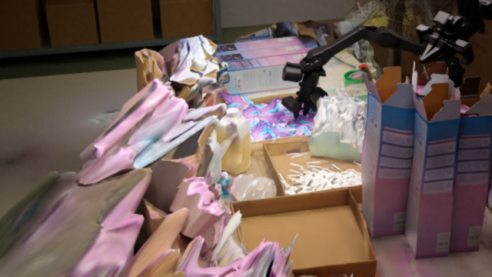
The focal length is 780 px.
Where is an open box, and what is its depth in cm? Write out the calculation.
Pixel: (421, 214)
Edge pixels: (428, 258), (436, 83)
Apparent size = √((436 − 428)² + (258 − 83)²) = 175 px
True size ≈ 47.9 cm
Depth = focal length × true size ÷ apparent size = 780 × 47.9 ÷ 175 = 213.5 cm
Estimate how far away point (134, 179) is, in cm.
212.5
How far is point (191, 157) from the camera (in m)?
2.166
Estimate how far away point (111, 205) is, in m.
2.089
